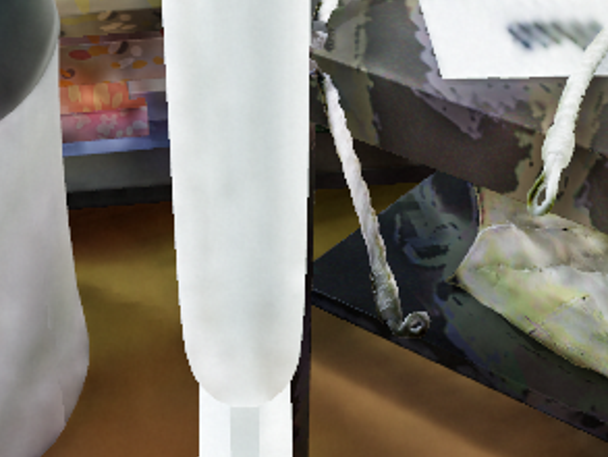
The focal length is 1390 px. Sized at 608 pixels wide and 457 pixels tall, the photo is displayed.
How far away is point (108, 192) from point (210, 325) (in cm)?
146.5

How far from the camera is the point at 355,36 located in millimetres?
892

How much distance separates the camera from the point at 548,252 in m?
1.06

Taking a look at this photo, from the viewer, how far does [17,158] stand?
3.484 ft

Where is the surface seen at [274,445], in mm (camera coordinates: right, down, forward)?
(-2, 14, 89)

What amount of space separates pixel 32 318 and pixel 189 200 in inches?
44.23

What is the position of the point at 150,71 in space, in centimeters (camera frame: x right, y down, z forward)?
(-17.1, -17.5, 153.4)

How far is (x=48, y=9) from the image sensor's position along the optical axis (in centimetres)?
108.6

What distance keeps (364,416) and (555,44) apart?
0.48 m

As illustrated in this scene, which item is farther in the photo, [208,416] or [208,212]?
[208,416]

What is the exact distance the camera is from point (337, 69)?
2.836ft

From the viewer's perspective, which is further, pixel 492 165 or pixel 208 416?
pixel 492 165

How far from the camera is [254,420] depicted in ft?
0.26

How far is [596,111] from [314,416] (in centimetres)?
52.4

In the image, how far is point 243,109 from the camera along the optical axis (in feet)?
0.18

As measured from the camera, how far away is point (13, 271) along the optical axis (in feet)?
3.63

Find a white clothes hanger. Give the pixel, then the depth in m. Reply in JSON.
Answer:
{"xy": [227, 3], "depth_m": 0.053}
